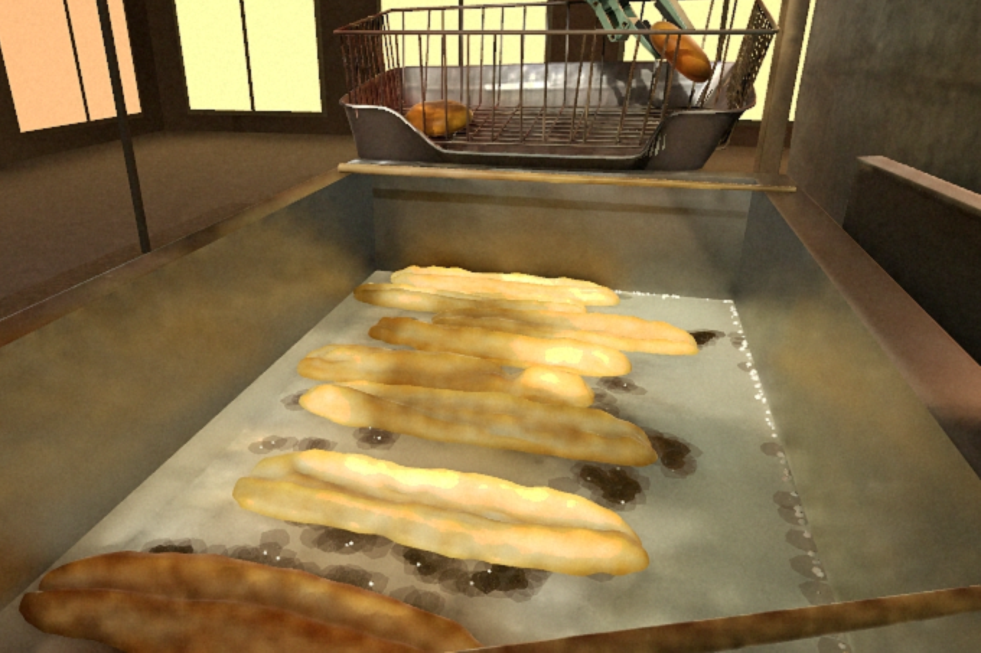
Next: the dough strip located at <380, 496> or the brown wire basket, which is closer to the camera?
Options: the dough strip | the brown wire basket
the dough strip
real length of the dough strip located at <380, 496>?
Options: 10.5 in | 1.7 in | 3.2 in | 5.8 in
10.5 in
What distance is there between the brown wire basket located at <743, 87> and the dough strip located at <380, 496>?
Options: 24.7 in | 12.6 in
24.7 in
